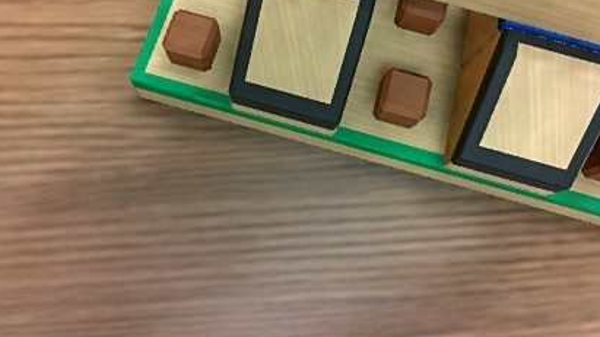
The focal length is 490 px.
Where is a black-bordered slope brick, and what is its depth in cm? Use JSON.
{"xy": [539, 120], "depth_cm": 12.5}
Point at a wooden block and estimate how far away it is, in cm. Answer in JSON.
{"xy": [482, 24], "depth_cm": 14.2}
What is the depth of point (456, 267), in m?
0.153
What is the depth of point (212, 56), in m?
0.147
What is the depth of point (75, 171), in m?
0.155
